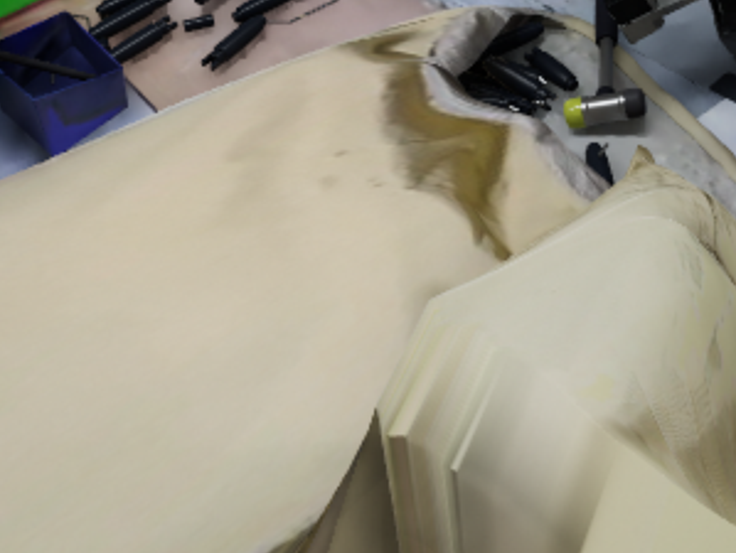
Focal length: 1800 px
How far is it from the point at (x=232, y=360) over to the point at (x=503, y=360)?
A. 27.5 cm
B. 4.2 cm
C. 7.8 cm
D. 14.7 cm
Answer: A
Please tell me the depth of the point at (x=582, y=443) as seen from the camera.
A. 91.1 cm
B. 164.4 cm
C. 50.5 cm
Answer: A
Depth reading at the point at (x=232, y=360)?
A. 293.4 cm
B. 186.4 cm
C. 118.4 cm
D. 75.2 cm
Answer: C
Which has the larger depth value, the point at (x=94, y=84) or the point at (x=503, y=360)?
A. the point at (x=94, y=84)
B. the point at (x=503, y=360)
Answer: A
What's the depth to the point at (x=683, y=482)?
A. 91.3 cm
B. 178.8 cm
Answer: A
What is the distance between the point at (x=582, y=443) and the point at (x=254, y=431), measured point to point?
A. 18.5 cm
B. 30.2 cm
Answer: B
is the point at (x=254, y=431) nearer to camera compared to the point at (x=436, y=406)
A. Yes
B. No
Answer: B
